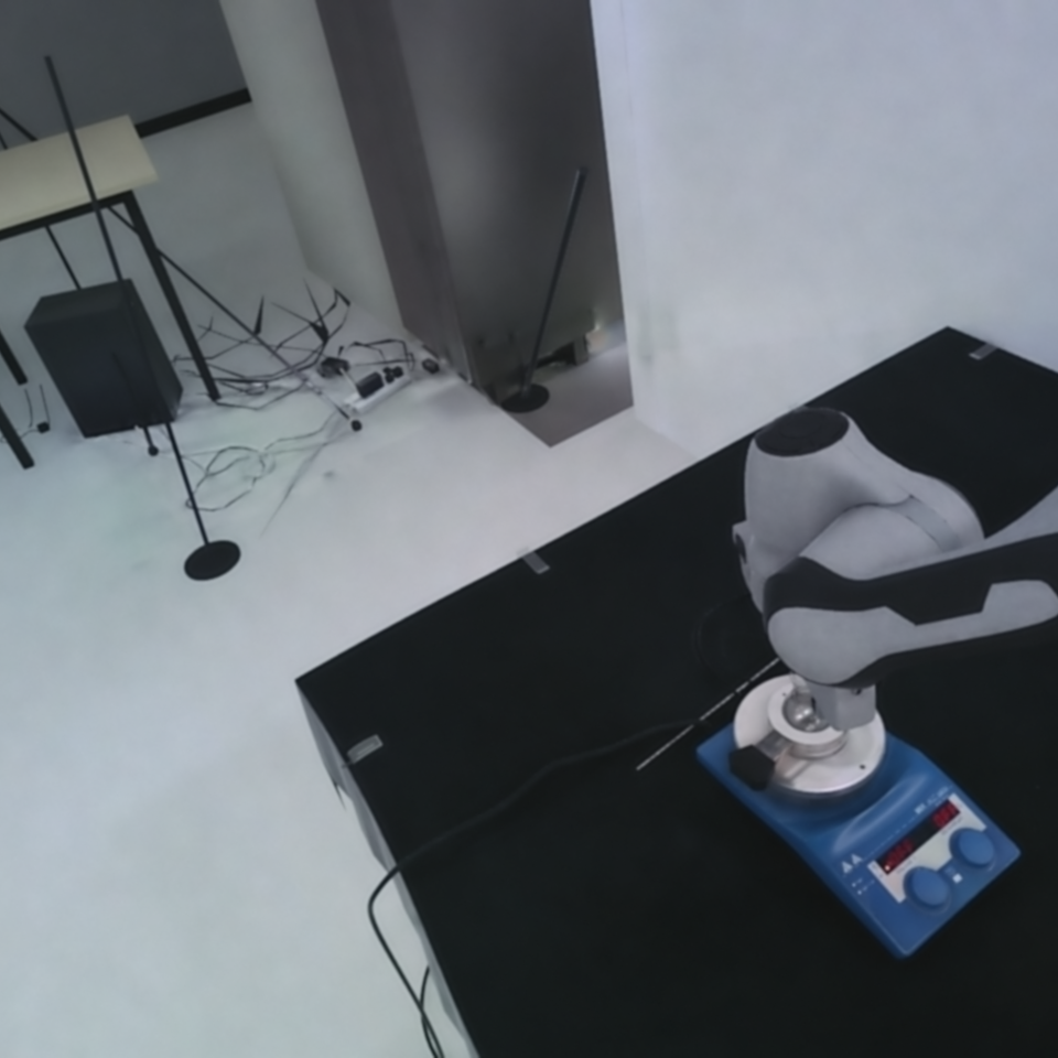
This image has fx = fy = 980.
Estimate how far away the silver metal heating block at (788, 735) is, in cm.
92.2
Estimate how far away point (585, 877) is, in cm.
99.0
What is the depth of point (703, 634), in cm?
121.1
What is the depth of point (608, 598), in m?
1.285
